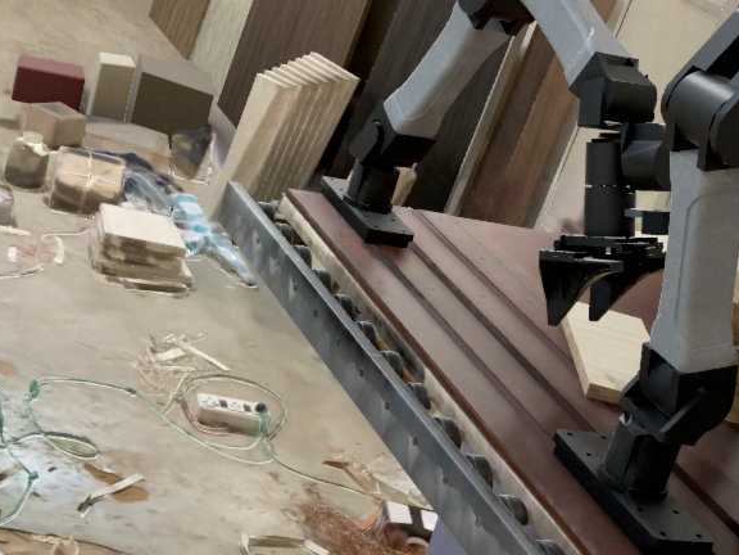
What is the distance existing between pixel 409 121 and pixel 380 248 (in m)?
0.169

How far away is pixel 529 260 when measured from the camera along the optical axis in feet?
6.780

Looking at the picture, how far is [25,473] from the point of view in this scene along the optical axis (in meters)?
3.013

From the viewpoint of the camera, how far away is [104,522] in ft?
9.606

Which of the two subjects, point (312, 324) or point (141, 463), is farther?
point (141, 463)

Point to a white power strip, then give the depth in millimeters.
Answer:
(200,402), 3477 millimeters

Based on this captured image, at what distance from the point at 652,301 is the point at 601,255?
0.448 metres

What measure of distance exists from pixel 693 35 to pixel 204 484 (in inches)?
56.86

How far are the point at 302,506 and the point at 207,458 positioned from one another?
0.822ft

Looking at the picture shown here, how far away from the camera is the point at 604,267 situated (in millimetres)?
1584

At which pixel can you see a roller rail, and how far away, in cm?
(318, 311), 175.2 cm

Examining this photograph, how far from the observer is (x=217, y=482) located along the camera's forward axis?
3227 mm

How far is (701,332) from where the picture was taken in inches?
51.71

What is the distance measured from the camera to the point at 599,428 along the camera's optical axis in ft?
5.115

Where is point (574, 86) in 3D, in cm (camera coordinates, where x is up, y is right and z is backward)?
(21.1, 22.7, -163.5)

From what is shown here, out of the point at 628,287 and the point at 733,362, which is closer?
the point at 733,362

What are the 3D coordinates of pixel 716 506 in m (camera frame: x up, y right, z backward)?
(-0.227, 0.343, -1.457)

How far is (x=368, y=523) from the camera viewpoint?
325.3 cm

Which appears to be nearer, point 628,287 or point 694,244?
point 694,244
